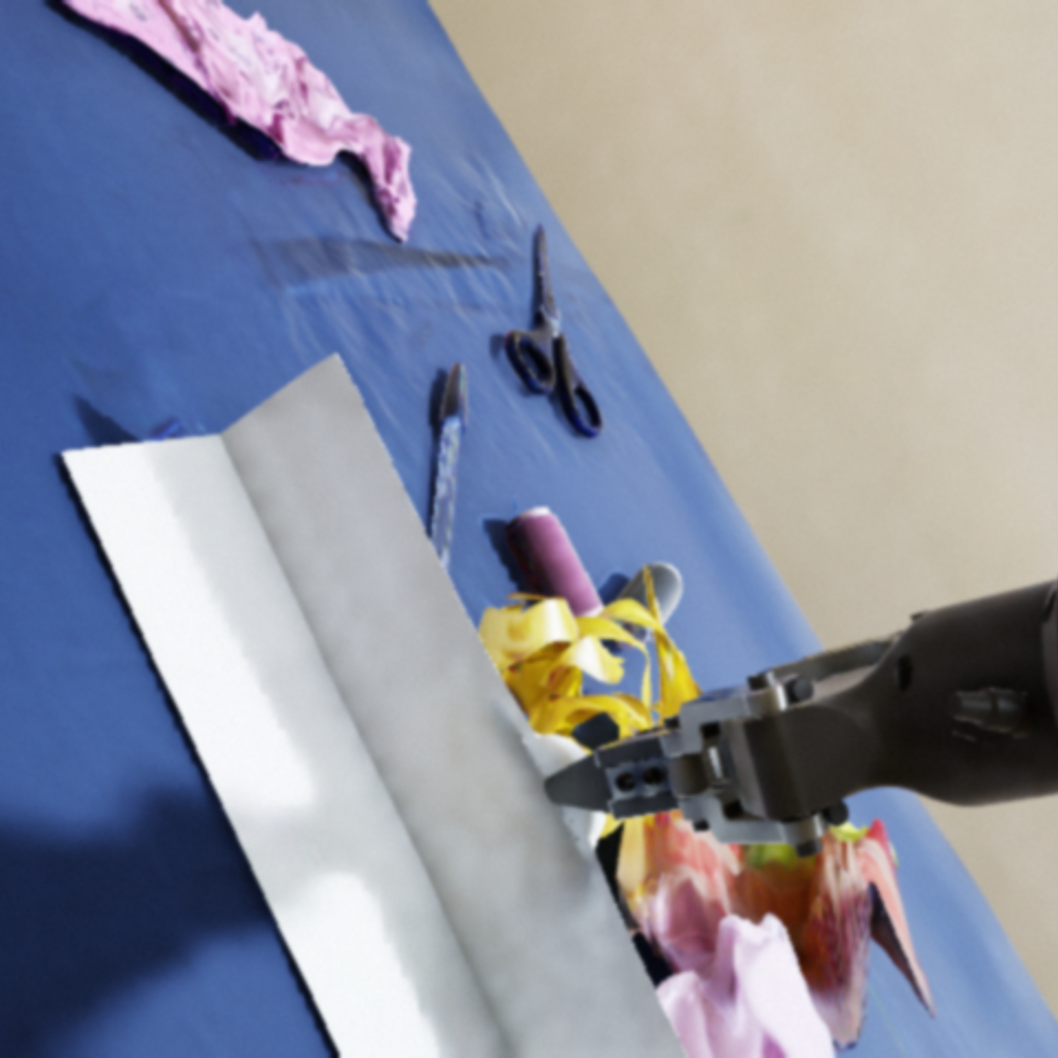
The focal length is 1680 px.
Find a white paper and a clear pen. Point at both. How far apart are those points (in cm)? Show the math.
White paper: pixel (256, 565), depth ≈ 51.9 cm
Clear pen: pixel (450, 437), depth ≈ 67.6 cm
Gap in the image plane ≈ 5.8 cm
Depth gap = 67.6 - 51.9 = 15.7 cm
Total distance = √(gap in the image plane² + depth gap²) = √(5.8² + 15.7²) = 16.7 cm
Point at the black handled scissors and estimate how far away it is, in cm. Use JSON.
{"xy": [563, 371], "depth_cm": 79.2}
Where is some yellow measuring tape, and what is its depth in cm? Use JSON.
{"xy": [532, 660], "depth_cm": 61.7}
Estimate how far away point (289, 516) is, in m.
0.523
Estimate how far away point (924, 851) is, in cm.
81.7
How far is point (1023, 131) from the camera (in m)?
1.165
